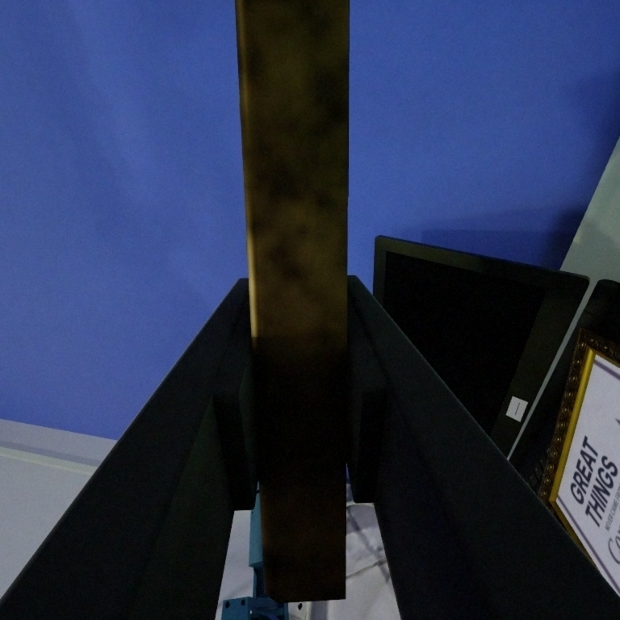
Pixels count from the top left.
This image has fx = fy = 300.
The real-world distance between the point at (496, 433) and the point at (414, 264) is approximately 10.2 inches.
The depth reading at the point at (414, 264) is 14.9 inches.
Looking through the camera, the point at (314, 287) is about 1.7 inches away.
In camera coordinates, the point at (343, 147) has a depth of 1.6 inches.
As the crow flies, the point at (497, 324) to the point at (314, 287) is 14.3 inches.
